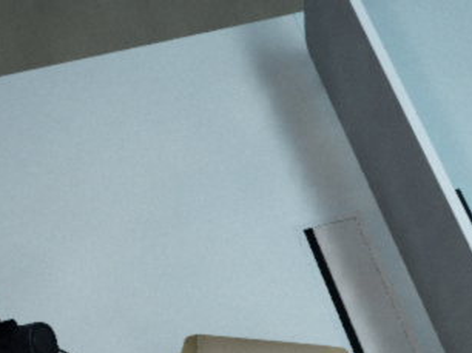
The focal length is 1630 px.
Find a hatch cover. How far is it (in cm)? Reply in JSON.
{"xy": [349, 250], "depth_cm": 270.6}
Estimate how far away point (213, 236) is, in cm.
272.3
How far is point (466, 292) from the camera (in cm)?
234.6
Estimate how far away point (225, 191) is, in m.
2.783
